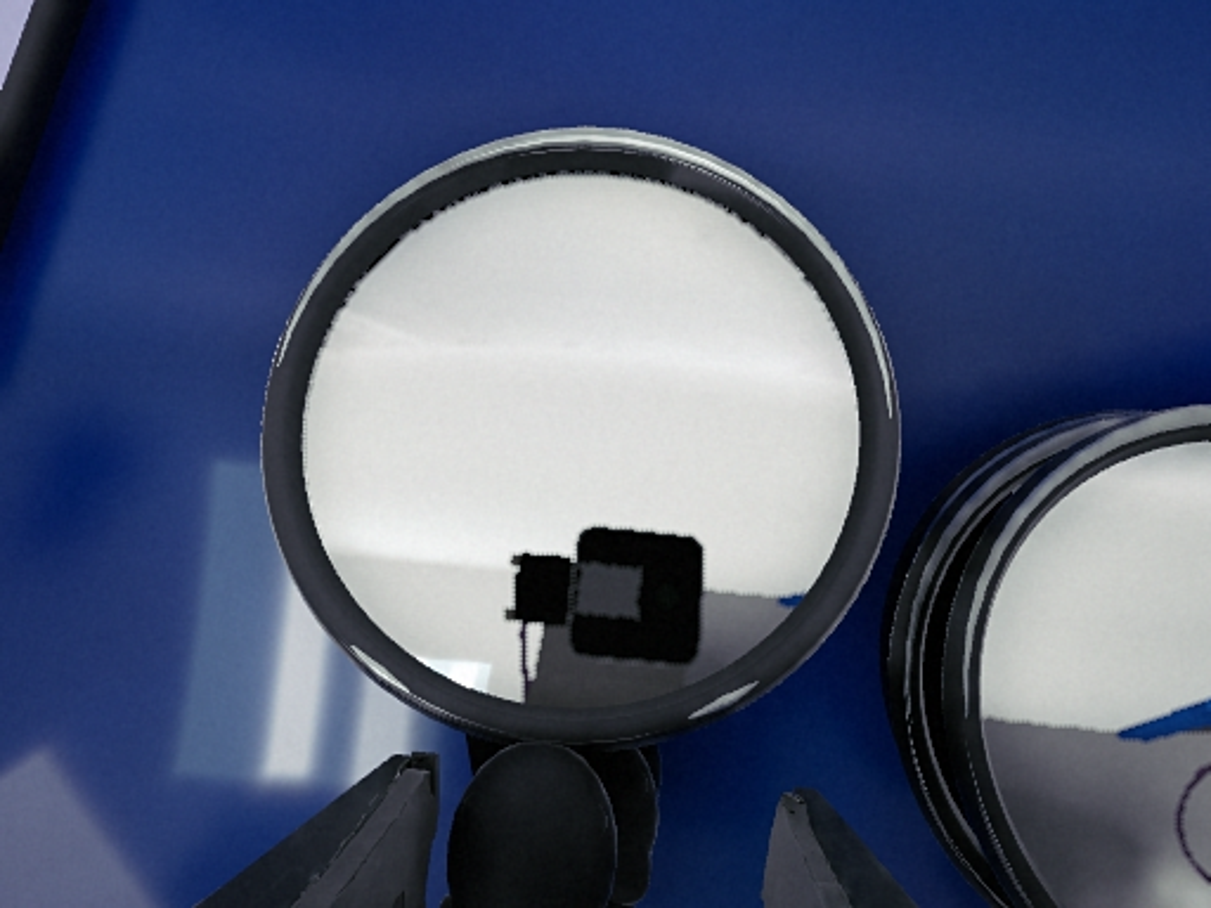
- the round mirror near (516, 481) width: 7.9 centimetres
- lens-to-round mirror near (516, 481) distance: 10.2 centimetres
